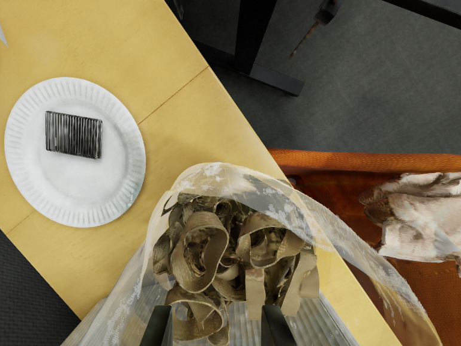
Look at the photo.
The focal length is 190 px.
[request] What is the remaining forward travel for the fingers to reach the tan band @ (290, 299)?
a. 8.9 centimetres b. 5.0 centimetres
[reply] b
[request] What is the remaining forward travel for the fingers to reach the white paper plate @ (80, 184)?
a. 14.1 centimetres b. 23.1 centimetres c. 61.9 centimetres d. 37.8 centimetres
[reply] b
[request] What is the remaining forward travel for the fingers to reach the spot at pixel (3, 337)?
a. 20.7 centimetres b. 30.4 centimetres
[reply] a
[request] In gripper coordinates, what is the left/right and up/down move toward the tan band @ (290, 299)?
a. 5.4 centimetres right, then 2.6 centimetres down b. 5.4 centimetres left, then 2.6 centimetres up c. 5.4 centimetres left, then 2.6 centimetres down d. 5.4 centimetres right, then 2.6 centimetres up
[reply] a
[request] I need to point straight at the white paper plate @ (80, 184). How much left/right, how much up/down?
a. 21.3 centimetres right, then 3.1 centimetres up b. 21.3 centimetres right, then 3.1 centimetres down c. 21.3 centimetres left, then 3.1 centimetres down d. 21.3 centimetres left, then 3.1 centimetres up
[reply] d
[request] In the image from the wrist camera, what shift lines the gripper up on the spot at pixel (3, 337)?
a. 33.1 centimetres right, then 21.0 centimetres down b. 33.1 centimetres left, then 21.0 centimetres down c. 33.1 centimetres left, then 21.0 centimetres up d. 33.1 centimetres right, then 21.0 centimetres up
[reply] b
